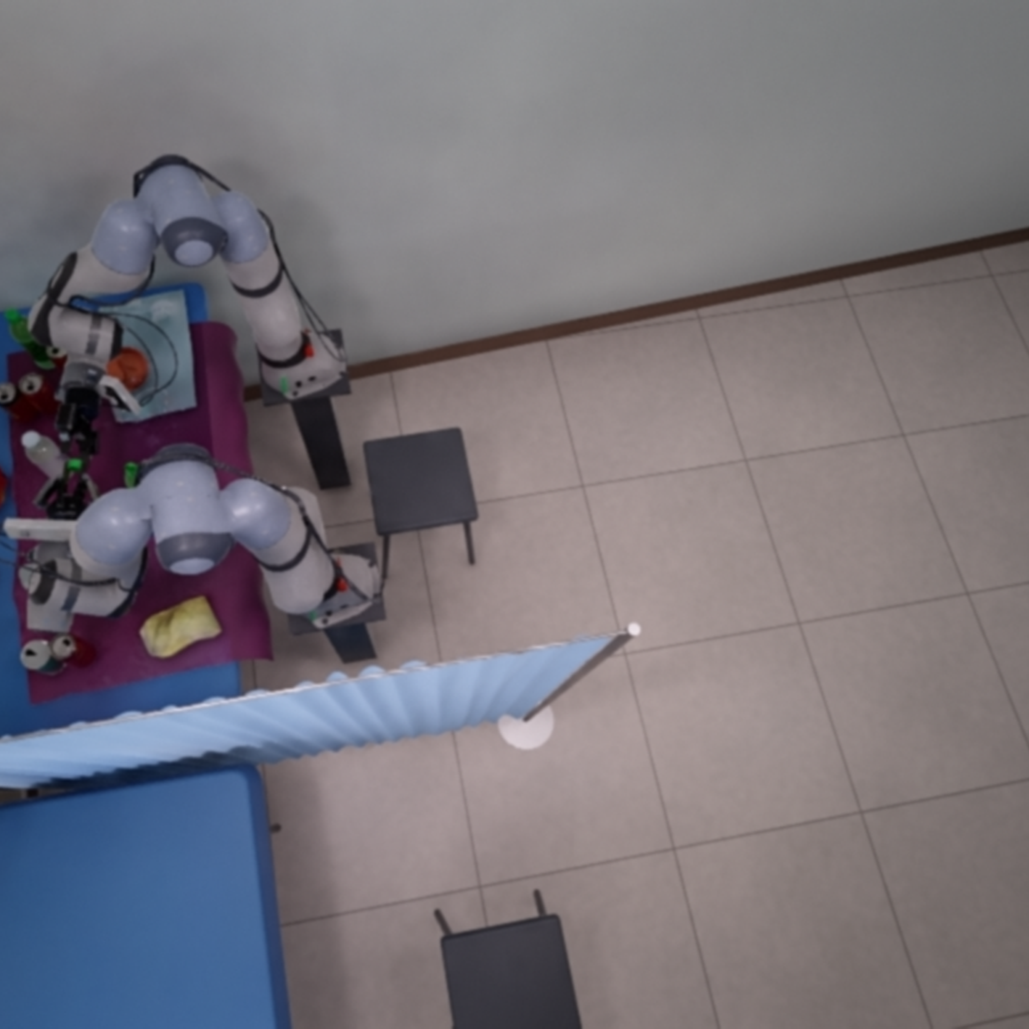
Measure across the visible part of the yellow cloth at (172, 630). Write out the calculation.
Actual span: about 16.3 cm
Opposite edges: (144, 643), (211, 613)
Span in the image = sqrt((211 - 144)^2 + (643 - 613)^2) = 73 px
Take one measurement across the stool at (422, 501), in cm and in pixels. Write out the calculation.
Actual span: about 29.4 cm
Opposite edges: (373, 509), (473, 494)
Span in the image = sqrt((473 - 373)^2 + (509 - 494)^2) = 101 px
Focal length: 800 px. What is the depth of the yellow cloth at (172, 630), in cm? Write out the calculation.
Distance from the camera = focal length * actual span / span in the image = 800 * 16.3 / 73 = 178.6 cm
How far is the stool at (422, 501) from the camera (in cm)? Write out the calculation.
Distance from the camera = focal length * actual span / span in the image = 800 * 29.4 / 101 = 232.9 cm
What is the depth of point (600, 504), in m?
2.803
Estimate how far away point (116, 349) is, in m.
1.732
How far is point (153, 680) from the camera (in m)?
1.842
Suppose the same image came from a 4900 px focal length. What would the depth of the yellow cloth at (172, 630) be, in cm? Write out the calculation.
Distance from the camera = focal length * actual span / span in the image = 4900 * 16.3 / 73 = 1094.1 cm
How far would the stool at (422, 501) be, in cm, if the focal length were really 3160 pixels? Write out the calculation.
Distance from the camera = focal length * actual span / span in the image = 3160 * 29.4 / 101 = 919.8 cm
